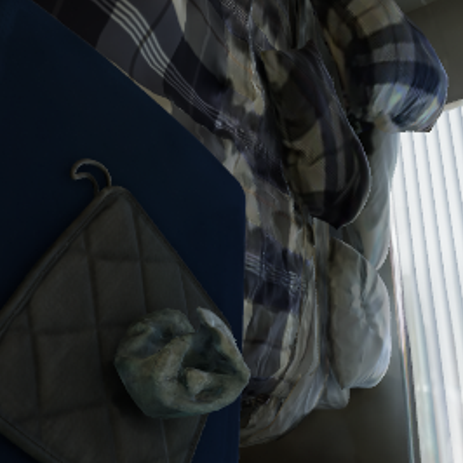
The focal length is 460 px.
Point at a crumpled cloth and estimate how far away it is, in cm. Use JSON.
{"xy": [157, 366], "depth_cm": 31.1}
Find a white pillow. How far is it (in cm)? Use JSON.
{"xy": [350, 333], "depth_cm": 120.4}
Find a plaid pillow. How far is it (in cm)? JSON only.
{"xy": [314, 166], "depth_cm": 117.3}
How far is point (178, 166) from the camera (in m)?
0.475
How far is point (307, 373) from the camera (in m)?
1.123
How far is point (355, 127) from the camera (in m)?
1.479
